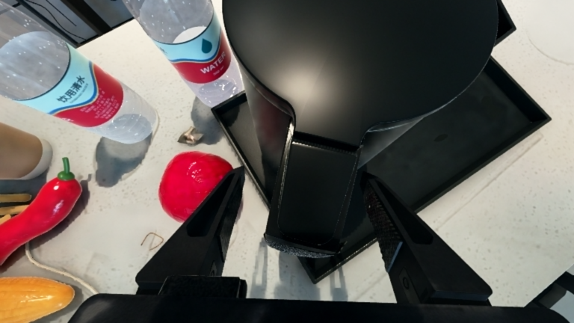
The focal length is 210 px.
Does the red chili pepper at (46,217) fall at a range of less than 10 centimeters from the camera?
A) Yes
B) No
B) No
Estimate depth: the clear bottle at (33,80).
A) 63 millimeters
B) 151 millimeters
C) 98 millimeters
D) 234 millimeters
B) 151 millimeters
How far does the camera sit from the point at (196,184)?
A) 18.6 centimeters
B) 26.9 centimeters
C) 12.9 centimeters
A) 18.6 centimeters
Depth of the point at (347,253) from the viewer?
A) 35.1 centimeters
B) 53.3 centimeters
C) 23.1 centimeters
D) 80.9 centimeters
C) 23.1 centimeters
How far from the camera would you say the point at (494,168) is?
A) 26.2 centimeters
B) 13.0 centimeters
A) 26.2 centimeters
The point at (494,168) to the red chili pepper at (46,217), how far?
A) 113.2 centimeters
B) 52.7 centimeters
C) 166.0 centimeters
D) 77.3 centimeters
B) 52.7 centimeters
